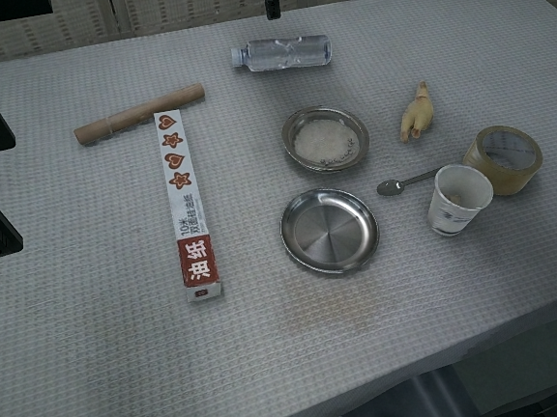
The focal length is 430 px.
### Which is farther from the spot the photo was taken from, the steel plate at [308, 230] or the clear plastic bottle at [316, 50]? Answer in a sentence.
The clear plastic bottle is deeper.

### Estimate depth: the spot at pixel [7, 31]. Tell me briefly.
Approximately 80.7 cm.

### Say how far the grey spoon at [382, 190] is from the steel plate at [308, 230]. Tell me briefly.
approx 13.6 cm

### How far would I have to move to get from the clear plastic bottle at [316, 50] to the brown rolling pin at [99, 130] in a straight line? Answer in a sentence.
That's roughly 40.4 cm.

### Depth of the metal bowl at [361, 128] from the viewer? Answer in a sentence.
I'd estimate 68.9 cm.

